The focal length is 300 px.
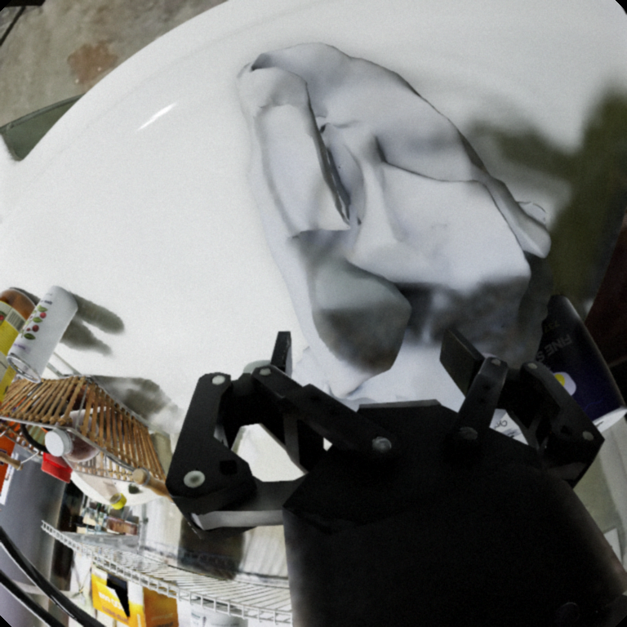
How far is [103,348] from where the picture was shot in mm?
295

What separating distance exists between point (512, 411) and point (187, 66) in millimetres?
244

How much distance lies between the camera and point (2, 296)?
0.20 m

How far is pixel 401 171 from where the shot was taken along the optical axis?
0.451 feet

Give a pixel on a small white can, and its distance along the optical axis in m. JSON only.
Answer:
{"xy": [42, 348], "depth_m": 0.188}

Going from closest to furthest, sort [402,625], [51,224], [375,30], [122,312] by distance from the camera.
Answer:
1. [402,625]
2. [375,30]
3. [51,224]
4. [122,312]

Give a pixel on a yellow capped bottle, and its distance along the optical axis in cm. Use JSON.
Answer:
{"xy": [92, 471], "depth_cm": 37.0}

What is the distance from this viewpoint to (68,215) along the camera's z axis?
169 millimetres

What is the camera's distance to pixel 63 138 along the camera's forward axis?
0.492 feet

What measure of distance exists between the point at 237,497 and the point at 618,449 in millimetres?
857

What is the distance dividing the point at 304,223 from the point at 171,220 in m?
0.10

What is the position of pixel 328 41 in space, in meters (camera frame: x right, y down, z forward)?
(0.008, -0.136, 0.106)

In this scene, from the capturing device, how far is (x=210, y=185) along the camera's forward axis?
0.17m

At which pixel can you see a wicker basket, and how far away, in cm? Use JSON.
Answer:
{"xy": [70, 389], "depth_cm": 30.5}

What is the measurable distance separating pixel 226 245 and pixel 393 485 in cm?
18.3

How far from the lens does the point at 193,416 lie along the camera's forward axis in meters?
0.09

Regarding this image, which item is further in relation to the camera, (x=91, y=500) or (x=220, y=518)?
(x=91, y=500)

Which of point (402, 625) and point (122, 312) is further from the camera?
point (122, 312)

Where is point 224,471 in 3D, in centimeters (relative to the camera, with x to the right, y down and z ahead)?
(-2.4, 4.3, 7.2)

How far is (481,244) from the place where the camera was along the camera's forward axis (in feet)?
0.45
